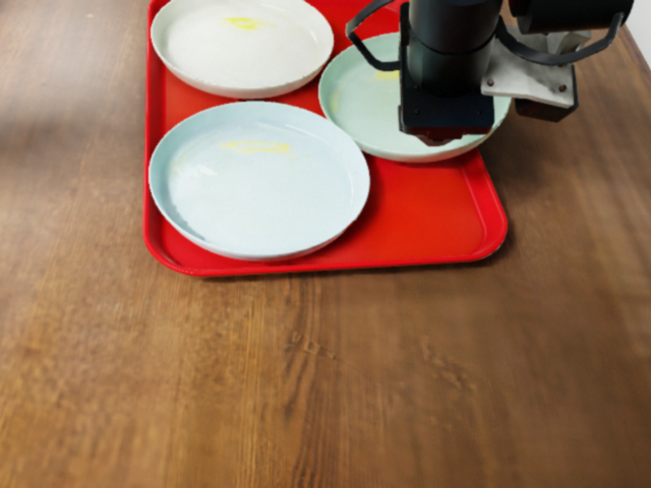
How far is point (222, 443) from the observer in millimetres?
473

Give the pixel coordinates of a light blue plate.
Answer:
(216, 178)

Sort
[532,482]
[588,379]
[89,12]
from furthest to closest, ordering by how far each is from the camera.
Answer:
[89,12] > [588,379] > [532,482]

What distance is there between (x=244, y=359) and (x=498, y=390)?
0.186m

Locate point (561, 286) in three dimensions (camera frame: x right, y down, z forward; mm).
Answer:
(196, 35, 587)

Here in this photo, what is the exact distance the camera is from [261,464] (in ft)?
1.529

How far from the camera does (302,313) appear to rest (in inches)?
21.50

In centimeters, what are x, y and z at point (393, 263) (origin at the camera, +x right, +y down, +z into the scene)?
(5.3, 1.6, 56.1)

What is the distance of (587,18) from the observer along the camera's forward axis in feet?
1.368

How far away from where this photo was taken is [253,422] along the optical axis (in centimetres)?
48.5

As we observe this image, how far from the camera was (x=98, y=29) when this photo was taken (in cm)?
75.8

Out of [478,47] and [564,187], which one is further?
[564,187]

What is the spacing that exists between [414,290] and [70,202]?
291mm

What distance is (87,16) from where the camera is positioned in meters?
0.772

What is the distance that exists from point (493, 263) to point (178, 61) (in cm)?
37.4

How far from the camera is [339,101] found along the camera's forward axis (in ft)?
2.326

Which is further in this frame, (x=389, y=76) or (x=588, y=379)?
(x=389, y=76)

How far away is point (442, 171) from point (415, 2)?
0.253 meters
